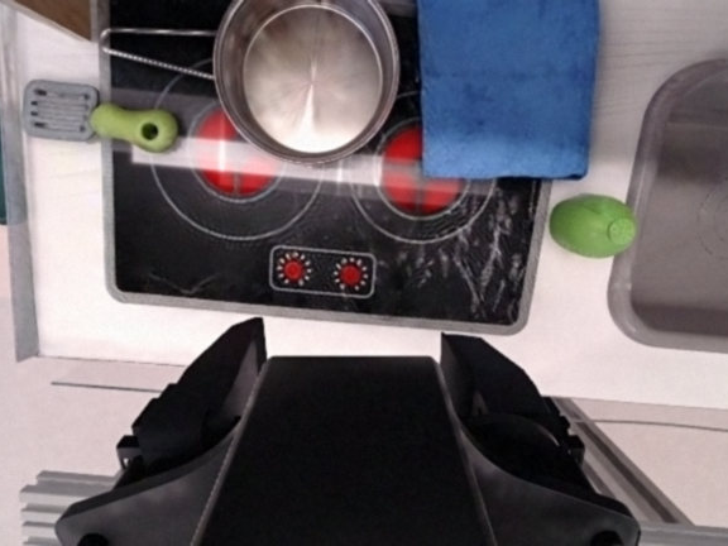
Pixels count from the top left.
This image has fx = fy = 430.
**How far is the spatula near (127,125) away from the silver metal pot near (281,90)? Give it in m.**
They're about 0.090 metres apart.

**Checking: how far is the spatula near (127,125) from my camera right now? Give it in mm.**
It's 241 millimetres away.

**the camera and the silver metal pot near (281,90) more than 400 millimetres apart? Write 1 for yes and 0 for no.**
0

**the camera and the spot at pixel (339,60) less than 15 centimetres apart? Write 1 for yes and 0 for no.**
0

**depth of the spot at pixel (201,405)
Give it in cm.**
It's 9.0 centimetres away.

